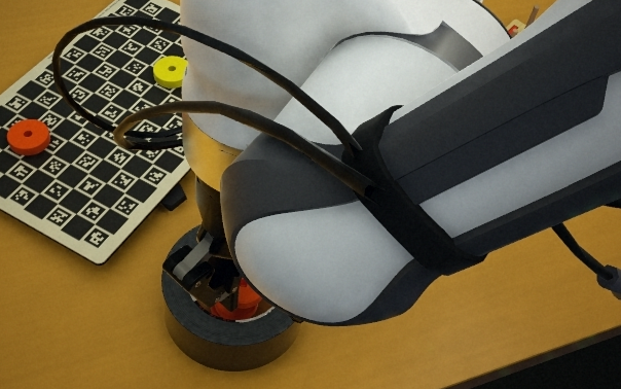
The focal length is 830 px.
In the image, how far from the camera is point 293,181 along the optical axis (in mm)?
323

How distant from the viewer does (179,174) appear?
2.454 feet

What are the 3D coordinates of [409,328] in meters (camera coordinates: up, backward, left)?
(-0.115, -0.703, -0.085)

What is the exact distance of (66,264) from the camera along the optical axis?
0.703m

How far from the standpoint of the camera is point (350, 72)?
1.201 feet

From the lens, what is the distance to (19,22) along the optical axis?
86.0cm

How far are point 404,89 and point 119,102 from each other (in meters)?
0.495

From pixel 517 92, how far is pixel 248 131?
0.213 metres

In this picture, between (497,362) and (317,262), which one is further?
(497,362)

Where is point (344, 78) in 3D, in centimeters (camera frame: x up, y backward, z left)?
(5.1, -36.4, -1.5)

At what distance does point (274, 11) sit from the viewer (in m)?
0.376

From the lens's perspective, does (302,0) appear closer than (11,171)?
Yes

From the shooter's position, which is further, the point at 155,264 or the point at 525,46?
the point at 155,264

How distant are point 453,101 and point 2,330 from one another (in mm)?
507

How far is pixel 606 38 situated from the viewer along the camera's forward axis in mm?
233

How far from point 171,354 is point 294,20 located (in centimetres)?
36.8

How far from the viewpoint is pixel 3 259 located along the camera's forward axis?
69.9 cm
